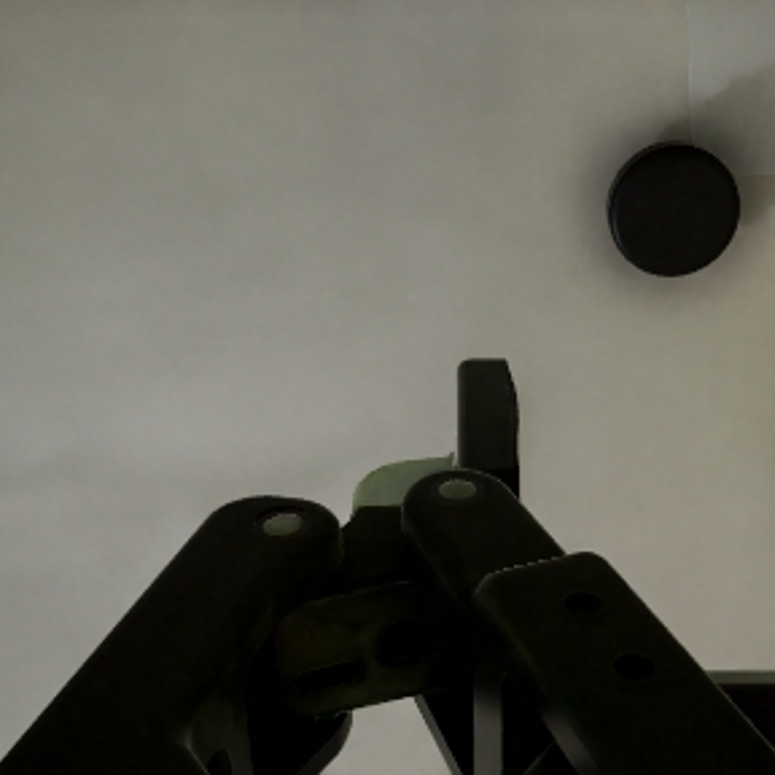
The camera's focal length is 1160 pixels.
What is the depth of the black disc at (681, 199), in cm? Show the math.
True span: about 2.1 cm
Opposite edges: (624, 256), (721, 160)
Span in pixels = sqrt((721 - 624)^2 + (256 - 160)^2) = 136 px
Distance = focal length * true span / span in pixels = 1160 * 2.1 / 136 = 17.9 cm
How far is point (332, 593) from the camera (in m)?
0.116
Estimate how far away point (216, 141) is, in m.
0.193
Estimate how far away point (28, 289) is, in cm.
20.3
